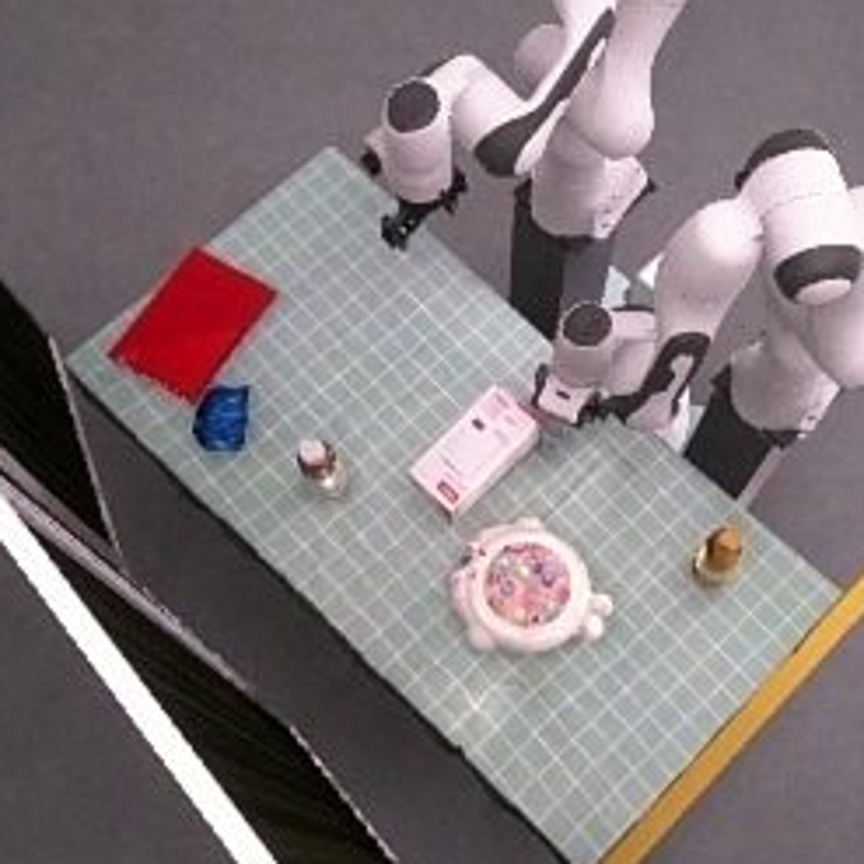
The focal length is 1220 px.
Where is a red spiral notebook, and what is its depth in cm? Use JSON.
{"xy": [201, 334], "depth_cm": 210.7}
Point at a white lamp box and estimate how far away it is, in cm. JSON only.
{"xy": [459, 470], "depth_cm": 195.9}
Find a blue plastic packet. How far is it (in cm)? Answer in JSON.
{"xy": [218, 432], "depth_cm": 203.1}
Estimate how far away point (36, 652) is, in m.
2.596
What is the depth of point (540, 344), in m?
2.126
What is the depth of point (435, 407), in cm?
208.2
